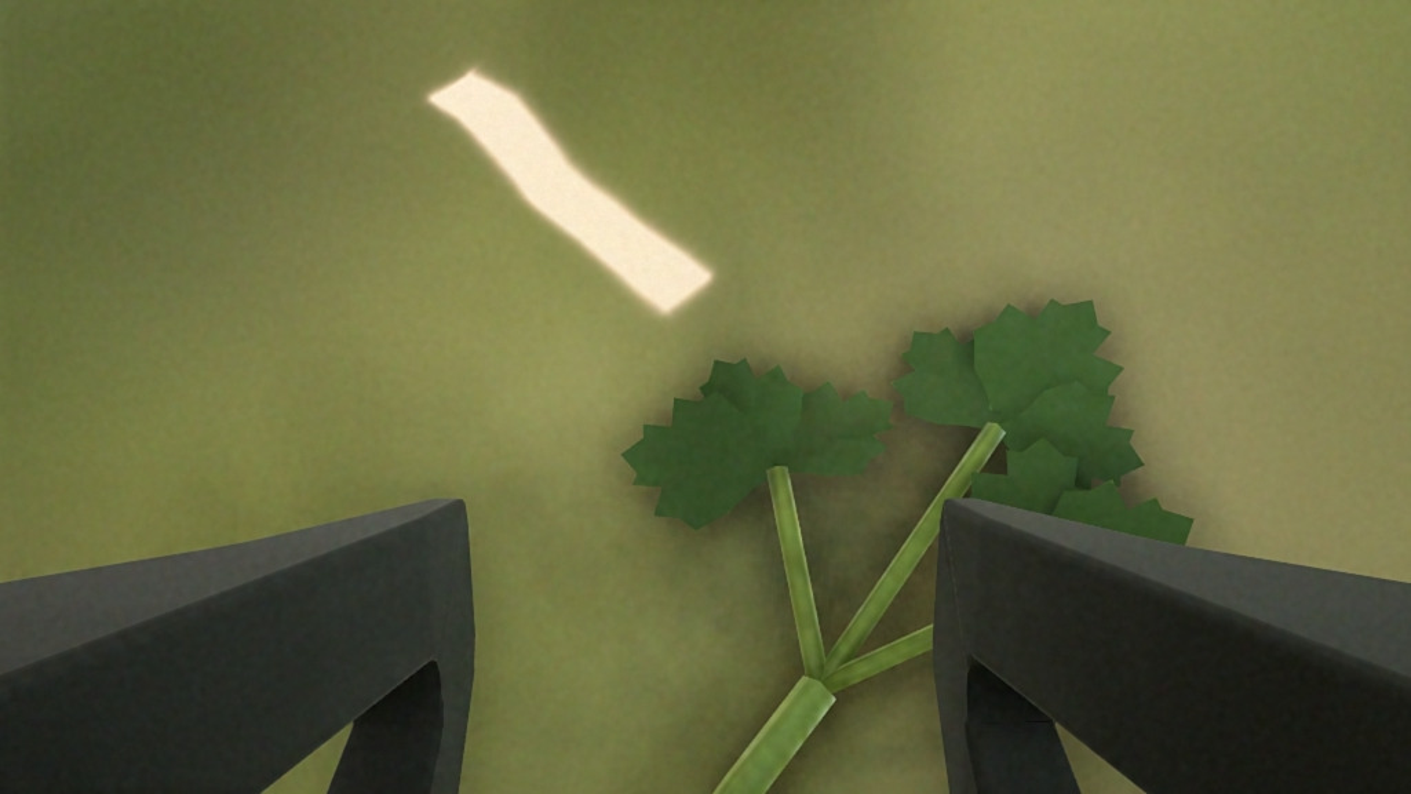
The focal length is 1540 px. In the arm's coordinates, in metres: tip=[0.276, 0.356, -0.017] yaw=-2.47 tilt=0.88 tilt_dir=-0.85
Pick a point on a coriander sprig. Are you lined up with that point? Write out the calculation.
Coriander sprig: pixel (1057, 412)
Where the gripper would land if it went straight down: (726, 702)
Error right in the image: about 0.033 m
Error up in the image: about 0.026 m
Image right, in the arm's axes = (cos(yaw), sin(yaw)) = (cos(-2.47), sin(-2.47)) = (-0.783, -0.622)
Image up, in the arm's axes = (-sin(yaw), cos(yaw)) = (0.622, -0.783)
Move = error right * image right + error up * image up = 0.033 * (-0.783, -0.622) + 0.026 * (0.622, -0.783) = (-0.010, -0.041) m
Goal = tip + move = (0.276, 0.356) + (-0.010, -0.041) = (0.266, 0.315) m
Distance to move = sqrt((-0.010)^2 + (-0.041)^2) = 0.042 m
Lined up (within 0.02 m)? 0.042 >= 0.02, so no
